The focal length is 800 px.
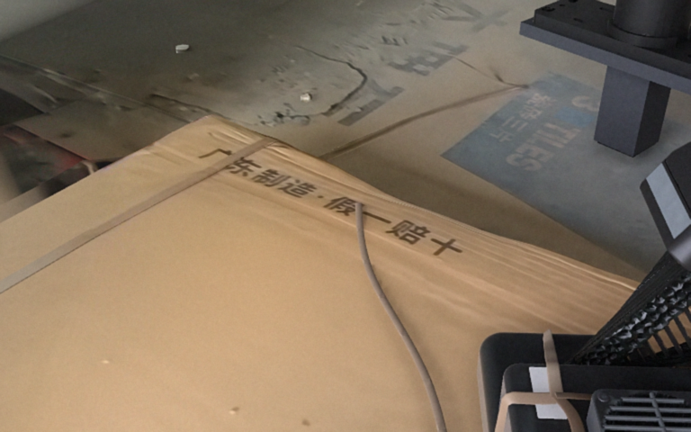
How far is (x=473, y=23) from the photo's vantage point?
3.301ft

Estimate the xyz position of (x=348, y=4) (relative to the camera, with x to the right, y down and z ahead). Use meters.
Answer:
(0.004, -0.278, 1.060)

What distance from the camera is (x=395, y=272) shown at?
435 mm

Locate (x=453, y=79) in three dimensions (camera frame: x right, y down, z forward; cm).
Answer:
(11.6, -14.7, 86.7)

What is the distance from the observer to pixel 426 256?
446 millimetres

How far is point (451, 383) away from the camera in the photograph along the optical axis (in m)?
0.373

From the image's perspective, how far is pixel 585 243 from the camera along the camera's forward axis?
24.80 inches

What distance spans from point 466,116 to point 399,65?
13.5cm

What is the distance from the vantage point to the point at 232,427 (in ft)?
1.159

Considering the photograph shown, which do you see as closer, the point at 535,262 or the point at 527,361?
the point at 527,361

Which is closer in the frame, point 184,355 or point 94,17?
point 184,355

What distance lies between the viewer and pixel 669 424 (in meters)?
0.271

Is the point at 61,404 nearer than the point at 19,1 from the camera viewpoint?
Yes

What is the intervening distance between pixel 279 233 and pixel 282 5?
0.660 metres

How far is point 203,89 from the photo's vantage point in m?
0.850

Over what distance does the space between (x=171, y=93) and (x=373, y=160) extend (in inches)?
9.82

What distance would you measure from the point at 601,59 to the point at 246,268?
404 millimetres
